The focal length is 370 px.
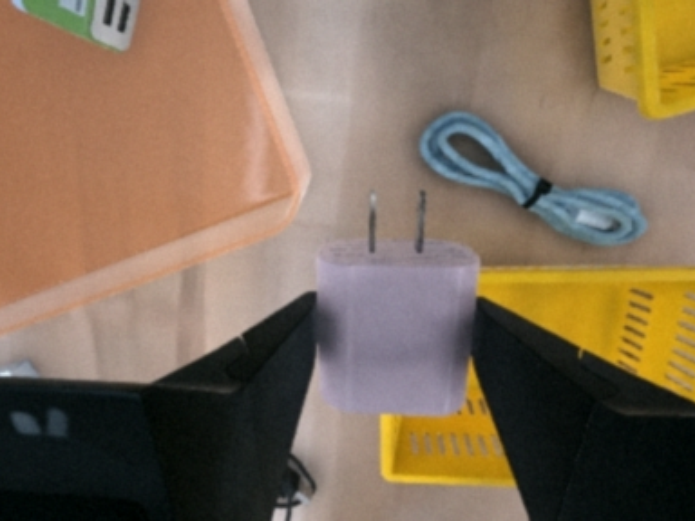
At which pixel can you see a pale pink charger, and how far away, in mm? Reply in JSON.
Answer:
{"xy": [364, 319], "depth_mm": 93}

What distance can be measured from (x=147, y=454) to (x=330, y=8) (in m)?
0.206

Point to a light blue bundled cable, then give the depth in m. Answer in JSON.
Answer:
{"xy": [614, 214], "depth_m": 0.188}

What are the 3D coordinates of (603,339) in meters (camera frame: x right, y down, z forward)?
(0.148, 0.046, 0.223)

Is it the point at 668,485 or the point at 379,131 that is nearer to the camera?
the point at 668,485

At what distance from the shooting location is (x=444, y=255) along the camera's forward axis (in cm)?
9.7

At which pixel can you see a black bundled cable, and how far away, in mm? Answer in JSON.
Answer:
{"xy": [299, 491], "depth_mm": 245}

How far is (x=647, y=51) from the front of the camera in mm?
132

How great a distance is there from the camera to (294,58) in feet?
0.620

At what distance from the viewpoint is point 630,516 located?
0.163 ft

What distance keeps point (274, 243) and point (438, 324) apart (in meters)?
0.143

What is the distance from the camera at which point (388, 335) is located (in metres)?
0.094

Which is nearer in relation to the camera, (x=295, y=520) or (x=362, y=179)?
(x=362, y=179)

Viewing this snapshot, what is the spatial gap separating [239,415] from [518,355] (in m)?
0.055

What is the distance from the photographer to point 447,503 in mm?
265

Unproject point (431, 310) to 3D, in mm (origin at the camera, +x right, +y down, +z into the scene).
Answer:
(20, 12, 92)

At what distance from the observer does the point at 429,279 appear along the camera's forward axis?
0.295 feet

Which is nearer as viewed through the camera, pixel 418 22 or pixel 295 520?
pixel 418 22

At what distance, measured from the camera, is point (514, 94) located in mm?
190

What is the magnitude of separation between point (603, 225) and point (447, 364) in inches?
5.95
